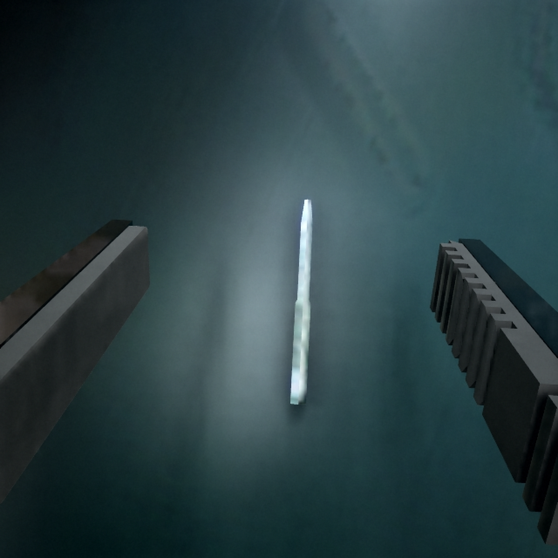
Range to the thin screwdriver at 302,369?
18.0 cm

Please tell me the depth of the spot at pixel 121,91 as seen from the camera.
19.8 cm

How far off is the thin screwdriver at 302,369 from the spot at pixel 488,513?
7.5 cm

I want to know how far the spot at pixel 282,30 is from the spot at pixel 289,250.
7.9 cm

